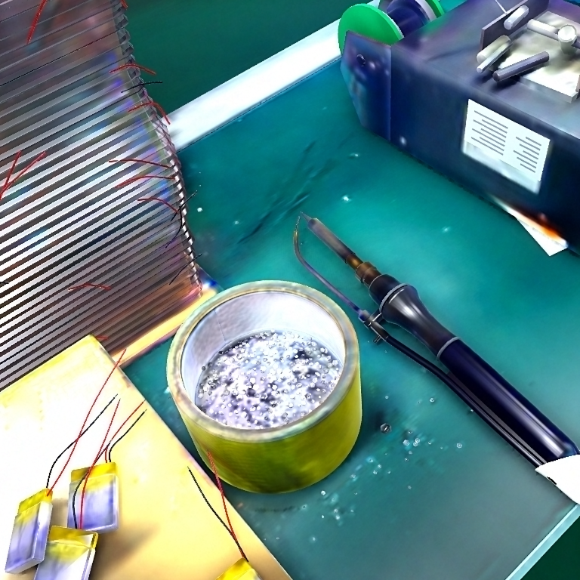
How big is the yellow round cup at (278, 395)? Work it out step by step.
Actual size ≈ 10.1 cm
Edge pixels: (228, 288), (318, 481)
Size in pixels = √((318 − 228)² + (481 − 288)²) = 213 px
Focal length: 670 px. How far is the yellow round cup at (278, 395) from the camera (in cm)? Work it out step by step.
Distance = focal length × actual size / size in pixels = 670 × 10.1 / 213 = 31.8 cm
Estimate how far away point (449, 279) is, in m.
0.391
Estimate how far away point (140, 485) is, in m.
0.285
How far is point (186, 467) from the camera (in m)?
0.288
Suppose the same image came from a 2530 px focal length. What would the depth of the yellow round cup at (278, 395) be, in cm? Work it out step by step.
Distance = focal length × actual size / size in pixels = 2530 × 10.1 / 213 = 120.0 cm
